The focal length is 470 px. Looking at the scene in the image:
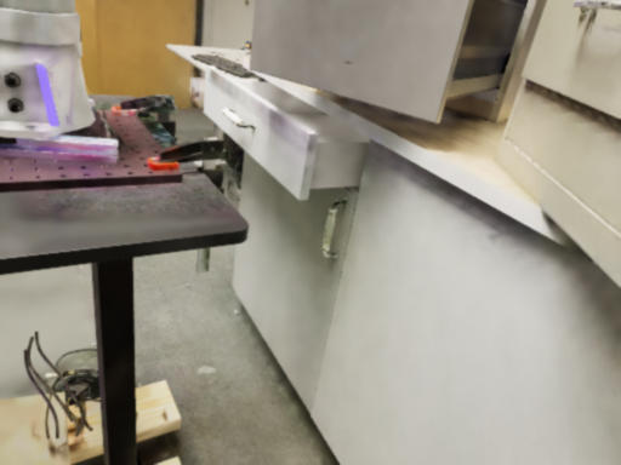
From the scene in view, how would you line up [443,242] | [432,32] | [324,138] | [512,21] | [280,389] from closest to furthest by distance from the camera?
1. [432,32]
2. [443,242]
3. [512,21]
4. [324,138]
5. [280,389]

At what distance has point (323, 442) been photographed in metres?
1.285

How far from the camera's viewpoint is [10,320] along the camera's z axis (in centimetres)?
151.5

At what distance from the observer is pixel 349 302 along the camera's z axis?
1.008m

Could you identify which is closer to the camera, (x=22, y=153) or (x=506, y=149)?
(x=22, y=153)

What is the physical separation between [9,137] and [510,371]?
71.9 cm

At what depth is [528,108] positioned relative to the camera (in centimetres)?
64.6

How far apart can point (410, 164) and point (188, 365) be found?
1.004 metres

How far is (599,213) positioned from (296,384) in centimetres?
98.3

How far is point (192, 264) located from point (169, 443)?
0.868 metres

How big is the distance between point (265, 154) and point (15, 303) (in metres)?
1.145

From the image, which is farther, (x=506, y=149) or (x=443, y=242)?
(x=443, y=242)

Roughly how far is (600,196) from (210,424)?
113.3cm

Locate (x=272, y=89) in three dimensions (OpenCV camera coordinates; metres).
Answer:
(-0.109, -0.411, 1.353)

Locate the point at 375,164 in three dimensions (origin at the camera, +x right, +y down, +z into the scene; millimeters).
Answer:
(122, -128, 887)

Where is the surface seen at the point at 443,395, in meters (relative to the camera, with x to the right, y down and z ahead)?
(0.220, 0.270, 0.785)

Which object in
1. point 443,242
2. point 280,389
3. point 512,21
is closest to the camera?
point 443,242

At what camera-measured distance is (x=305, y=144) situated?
2.776 ft

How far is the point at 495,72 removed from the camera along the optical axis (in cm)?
100.6

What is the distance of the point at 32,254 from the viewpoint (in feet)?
1.410

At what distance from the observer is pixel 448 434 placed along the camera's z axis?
783 mm

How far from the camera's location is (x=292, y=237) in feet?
3.999

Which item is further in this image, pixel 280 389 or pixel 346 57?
pixel 280 389
